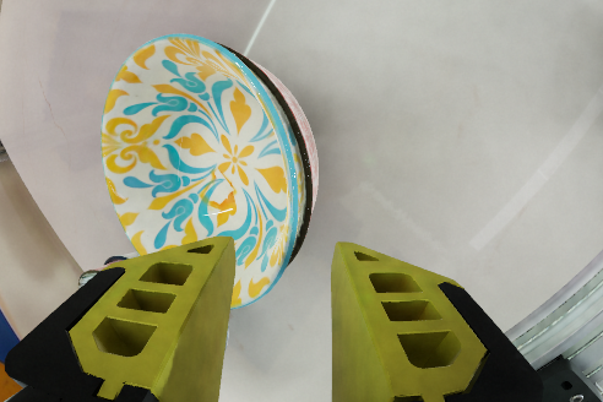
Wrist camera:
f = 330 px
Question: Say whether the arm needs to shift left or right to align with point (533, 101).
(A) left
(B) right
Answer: (B) right

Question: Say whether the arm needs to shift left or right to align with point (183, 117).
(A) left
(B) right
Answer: (A) left

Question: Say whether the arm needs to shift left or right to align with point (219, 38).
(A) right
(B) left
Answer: (B) left

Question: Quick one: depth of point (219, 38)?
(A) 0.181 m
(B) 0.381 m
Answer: (A) 0.181 m

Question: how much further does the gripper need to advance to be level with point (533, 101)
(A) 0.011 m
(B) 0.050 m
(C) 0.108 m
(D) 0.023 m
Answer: (B) 0.050 m

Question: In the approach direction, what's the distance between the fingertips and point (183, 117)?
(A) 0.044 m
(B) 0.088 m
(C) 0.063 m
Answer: (B) 0.088 m

